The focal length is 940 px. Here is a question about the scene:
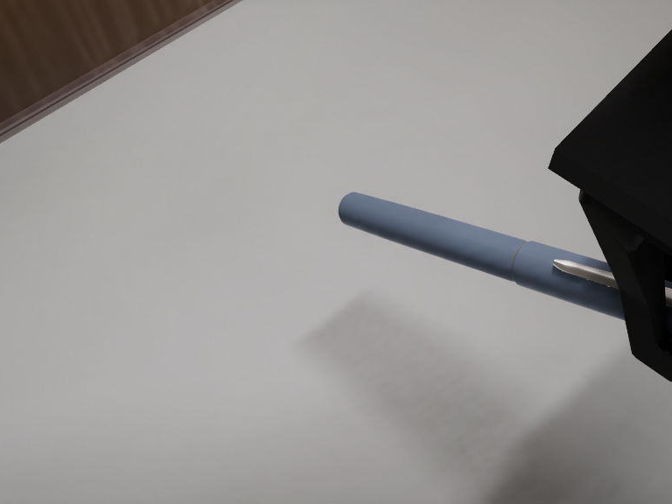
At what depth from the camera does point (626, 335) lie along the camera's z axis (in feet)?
1.183

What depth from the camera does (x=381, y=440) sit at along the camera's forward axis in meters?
0.345

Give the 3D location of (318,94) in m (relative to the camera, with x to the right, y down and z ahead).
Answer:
(-0.009, -0.079, 0.474)

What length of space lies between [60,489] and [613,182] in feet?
0.849

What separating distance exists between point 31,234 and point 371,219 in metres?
0.191

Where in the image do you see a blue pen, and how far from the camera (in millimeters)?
(377, 216), 318 millimeters

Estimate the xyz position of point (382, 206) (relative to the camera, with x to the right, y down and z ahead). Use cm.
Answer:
(1.6, -1.6, 31.9)

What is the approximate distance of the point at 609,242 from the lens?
214mm

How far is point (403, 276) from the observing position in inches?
15.46

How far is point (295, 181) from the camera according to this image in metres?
0.437

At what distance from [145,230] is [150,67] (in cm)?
11.8

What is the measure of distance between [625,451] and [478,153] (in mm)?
160

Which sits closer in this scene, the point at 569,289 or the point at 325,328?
the point at 569,289

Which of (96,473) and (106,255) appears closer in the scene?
(96,473)

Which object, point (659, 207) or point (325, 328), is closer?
point (659, 207)

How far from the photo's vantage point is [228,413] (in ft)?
1.184

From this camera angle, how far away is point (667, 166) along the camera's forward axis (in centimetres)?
16.7

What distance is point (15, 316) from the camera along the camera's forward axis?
0.405 m
